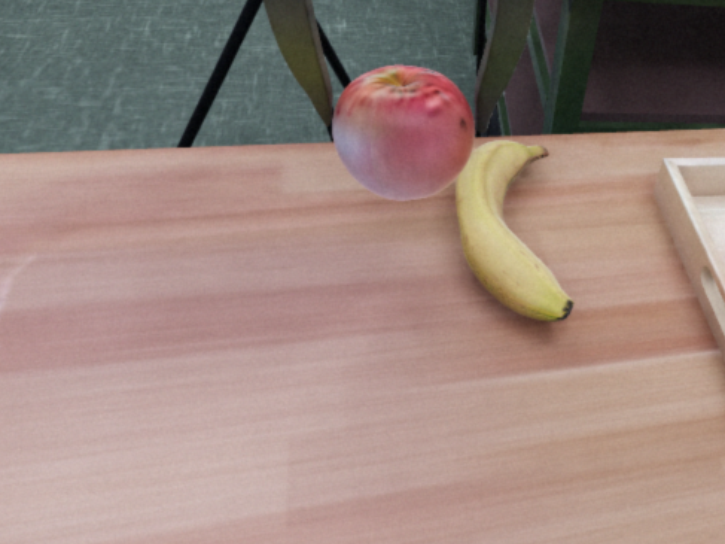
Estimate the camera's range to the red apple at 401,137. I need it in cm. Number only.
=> 36.5
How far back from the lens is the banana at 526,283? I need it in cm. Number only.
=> 42.3
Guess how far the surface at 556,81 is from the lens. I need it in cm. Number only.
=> 68.8
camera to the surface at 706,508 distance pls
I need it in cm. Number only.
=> 35.1
